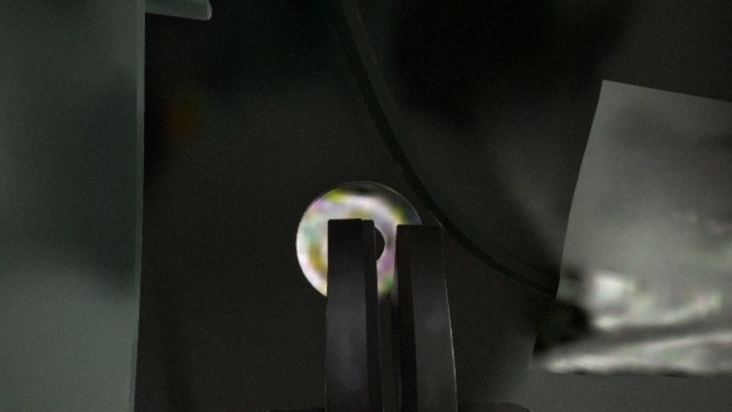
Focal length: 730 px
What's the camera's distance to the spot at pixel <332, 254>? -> around 4.2 inches
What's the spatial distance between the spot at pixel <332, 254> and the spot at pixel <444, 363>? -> around 1.0 inches
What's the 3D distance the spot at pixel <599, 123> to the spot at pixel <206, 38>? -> around 2.6 inches
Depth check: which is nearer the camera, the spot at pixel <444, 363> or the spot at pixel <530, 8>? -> the spot at pixel <444, 363>
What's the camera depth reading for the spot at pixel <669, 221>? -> around 5.0 inches
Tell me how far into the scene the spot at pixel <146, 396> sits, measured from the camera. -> around 5.5 inches
